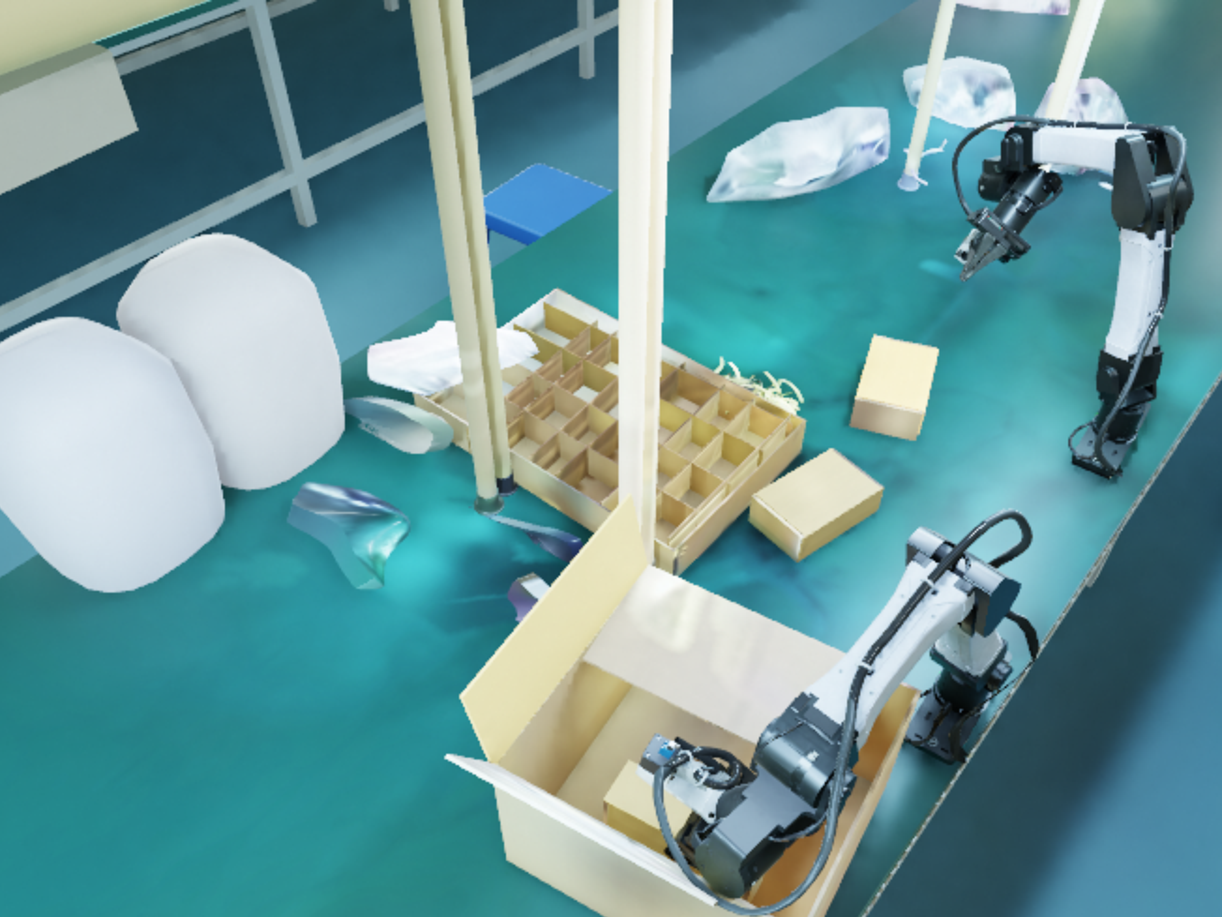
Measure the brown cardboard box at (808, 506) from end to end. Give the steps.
Real size ≈ 17.9 cm
Edges: (764, 535), (863, 471)
Size in the image = √((863 - 764)² + (535 - 471)²) = 118 px
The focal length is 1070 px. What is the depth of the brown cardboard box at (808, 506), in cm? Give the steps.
Depth = focal length × real size / size in the image = 1070 × 17.9 / 118 = 162.3 cm
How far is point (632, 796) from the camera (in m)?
1.12
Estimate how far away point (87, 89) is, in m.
0.36
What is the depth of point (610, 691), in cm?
131.6
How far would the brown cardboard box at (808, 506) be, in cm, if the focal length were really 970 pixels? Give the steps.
Depth = focal length × real size / size in the image = 970 × 17.9 / 118 = 147.1 cm
